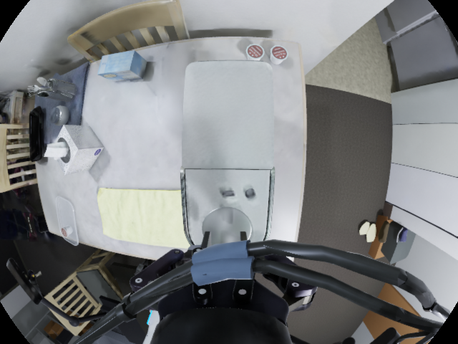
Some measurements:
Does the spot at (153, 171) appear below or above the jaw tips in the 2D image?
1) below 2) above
2
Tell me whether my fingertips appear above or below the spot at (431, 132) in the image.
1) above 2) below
2
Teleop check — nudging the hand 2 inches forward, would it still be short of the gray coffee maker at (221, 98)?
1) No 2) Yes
1
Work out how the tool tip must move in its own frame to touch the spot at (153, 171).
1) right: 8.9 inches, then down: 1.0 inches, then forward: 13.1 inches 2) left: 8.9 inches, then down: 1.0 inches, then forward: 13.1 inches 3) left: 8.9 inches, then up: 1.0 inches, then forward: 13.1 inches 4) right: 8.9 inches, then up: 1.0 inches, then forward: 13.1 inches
3
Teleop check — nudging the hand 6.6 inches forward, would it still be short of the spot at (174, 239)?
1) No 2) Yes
2
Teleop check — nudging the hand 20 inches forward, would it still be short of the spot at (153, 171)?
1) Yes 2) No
2
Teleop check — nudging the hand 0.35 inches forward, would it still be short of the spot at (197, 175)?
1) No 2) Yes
2
